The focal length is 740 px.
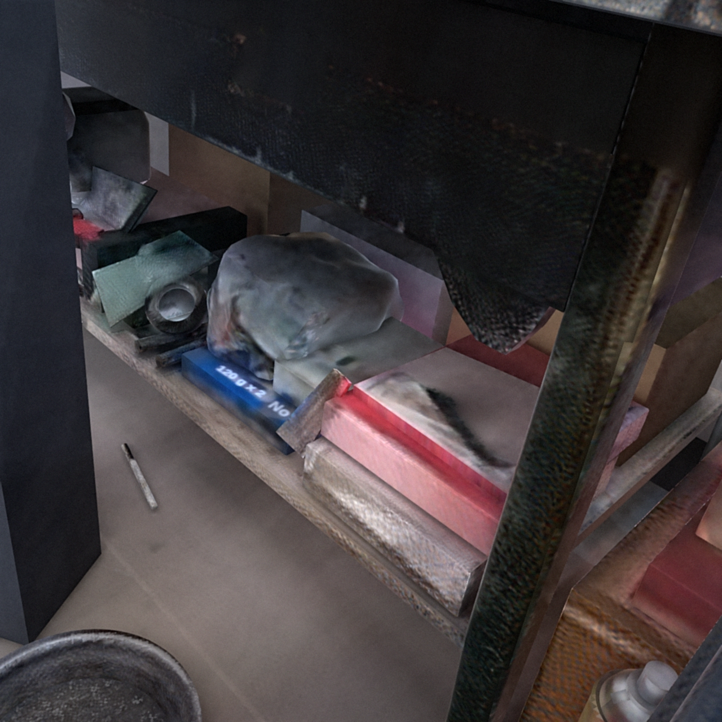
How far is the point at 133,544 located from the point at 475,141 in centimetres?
68.7

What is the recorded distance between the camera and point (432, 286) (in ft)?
3.13

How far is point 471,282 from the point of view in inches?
19.43

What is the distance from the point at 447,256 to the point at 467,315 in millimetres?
43

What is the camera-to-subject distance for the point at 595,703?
1.670 feet

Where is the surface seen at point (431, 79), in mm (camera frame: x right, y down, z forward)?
(44, -176, 464)

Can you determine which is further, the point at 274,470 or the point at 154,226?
the point at 154,226

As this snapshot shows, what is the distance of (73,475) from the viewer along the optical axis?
2.577 ft

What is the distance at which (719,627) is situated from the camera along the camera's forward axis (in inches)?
11.08

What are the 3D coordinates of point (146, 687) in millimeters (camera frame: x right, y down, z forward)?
(-216, 330, 750)

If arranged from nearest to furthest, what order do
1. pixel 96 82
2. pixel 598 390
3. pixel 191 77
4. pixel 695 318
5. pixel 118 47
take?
pixel 598 390 → pixel 191 77 → pixel 118 47 → pixel 96 82 → pixel 695 318

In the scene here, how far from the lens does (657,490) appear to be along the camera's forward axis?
3.743ft

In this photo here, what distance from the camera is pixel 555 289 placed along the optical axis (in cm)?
44.7

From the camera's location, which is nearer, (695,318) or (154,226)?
(695,318)

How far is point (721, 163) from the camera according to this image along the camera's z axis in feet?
1.27

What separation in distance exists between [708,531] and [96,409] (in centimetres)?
88.2

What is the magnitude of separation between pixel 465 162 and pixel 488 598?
1.079 feet

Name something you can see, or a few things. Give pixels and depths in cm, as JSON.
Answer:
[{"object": "red pink slab", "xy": [373, 429], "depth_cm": 66.9}, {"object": "bag", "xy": [259, 312], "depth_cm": 78.6}]
